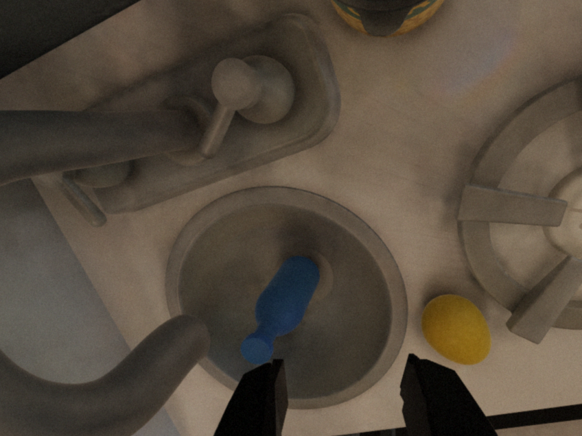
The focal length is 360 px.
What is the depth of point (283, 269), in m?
0.260
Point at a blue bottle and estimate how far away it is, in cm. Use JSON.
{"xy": [287, 291], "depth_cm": 22.8}
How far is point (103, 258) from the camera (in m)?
0.245
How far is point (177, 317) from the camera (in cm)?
14.0
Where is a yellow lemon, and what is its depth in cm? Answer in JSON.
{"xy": [454, 321], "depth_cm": 18.6}
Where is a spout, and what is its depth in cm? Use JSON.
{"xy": [54, 430], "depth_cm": 8.1}
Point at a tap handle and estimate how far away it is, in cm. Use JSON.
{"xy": [245, 85], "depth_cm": 13.6}
